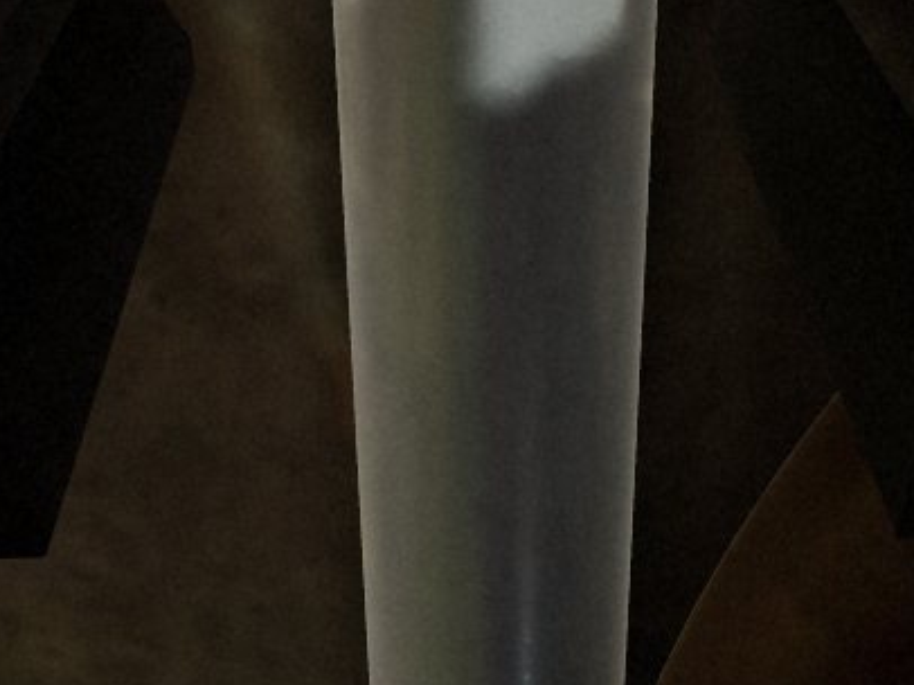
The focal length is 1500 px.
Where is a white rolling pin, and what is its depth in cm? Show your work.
Location: (521, 267)
Opposite edges: (345, 238), (646, 238)
Size in the image = 646 - 345 = 301 px
True size: about 2.6 cm
Depth = focal length * true size / size in the image = 1500 * 2.6 / 301 = 13.0 cm
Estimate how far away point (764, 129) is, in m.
0.091
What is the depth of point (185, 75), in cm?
10.2
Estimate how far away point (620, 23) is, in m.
0.115
